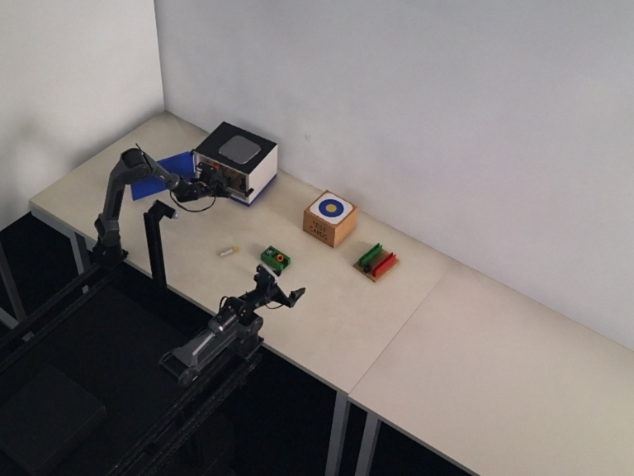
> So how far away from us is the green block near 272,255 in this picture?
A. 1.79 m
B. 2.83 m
B. 2.83 m
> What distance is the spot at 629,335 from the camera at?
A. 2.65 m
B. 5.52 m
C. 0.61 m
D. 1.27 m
A. 2.65 m
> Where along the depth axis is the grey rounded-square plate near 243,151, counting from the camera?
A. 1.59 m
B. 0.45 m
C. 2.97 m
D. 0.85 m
C. 2.97 m
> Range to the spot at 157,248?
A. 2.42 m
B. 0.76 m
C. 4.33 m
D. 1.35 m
A. 2.42 m
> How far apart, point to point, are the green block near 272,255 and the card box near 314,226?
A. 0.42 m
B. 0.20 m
B. 0.20 m
